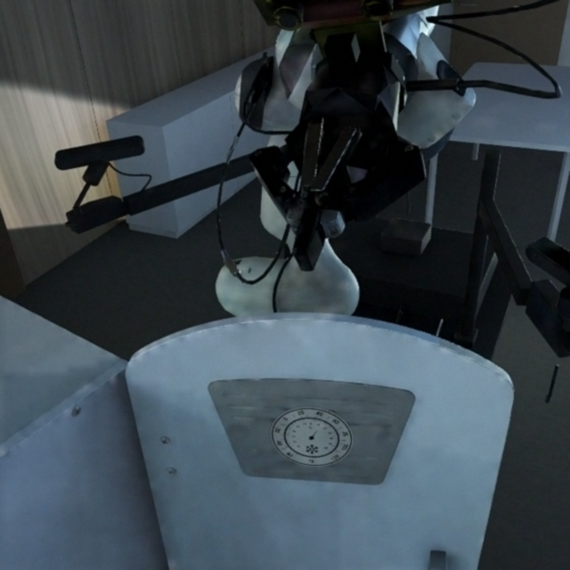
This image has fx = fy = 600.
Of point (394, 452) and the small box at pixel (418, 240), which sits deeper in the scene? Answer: small box at pixel (418, 240)
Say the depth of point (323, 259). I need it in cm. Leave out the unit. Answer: 102.2
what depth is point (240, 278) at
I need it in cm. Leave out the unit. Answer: 80.9
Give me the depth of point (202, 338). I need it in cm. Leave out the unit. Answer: 37.8
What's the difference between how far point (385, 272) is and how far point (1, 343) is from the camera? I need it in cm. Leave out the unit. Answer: 123.2
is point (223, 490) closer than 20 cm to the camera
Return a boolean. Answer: false
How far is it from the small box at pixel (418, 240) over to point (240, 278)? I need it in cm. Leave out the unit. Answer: 100.7
